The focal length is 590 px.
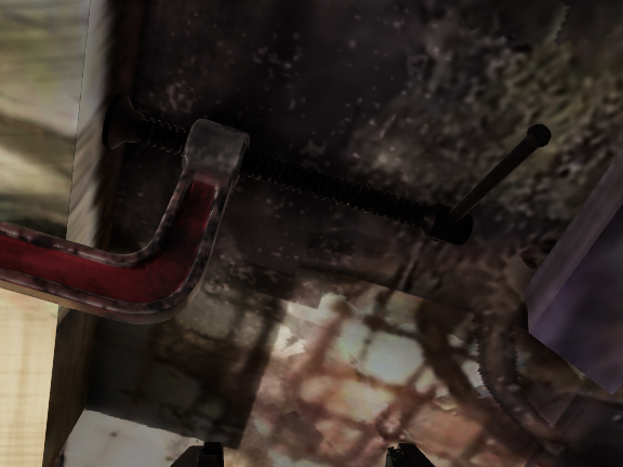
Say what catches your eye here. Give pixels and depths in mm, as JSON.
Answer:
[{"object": "red clamp", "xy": [173, 277], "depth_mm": 171}]

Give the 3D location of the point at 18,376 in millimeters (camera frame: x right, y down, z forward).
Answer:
(-103, 50, 209)

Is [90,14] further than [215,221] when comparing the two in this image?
No

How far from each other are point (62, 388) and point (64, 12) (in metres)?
0.142

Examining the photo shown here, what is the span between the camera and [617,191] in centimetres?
18.7

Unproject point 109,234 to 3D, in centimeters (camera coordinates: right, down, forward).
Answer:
(-7.7, 0.0, 22.7)

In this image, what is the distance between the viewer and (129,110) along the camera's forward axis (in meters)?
0.187

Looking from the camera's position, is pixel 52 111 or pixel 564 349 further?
pixel 564 349

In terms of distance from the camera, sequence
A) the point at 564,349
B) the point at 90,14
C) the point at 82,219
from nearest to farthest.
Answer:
1. the point at 90,14
2. the point at 82,219
3. the point at 564,349

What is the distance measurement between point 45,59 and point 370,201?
101 mm

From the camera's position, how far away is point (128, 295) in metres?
0.167

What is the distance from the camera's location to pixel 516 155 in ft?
0.493

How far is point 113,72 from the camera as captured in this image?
0.176 metres

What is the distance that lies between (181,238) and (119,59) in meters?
0.057

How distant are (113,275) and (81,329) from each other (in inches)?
2.85

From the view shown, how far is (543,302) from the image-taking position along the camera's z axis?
20.6cm

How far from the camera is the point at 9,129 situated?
0.537 feet

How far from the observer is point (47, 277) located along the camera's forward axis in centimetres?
16.5
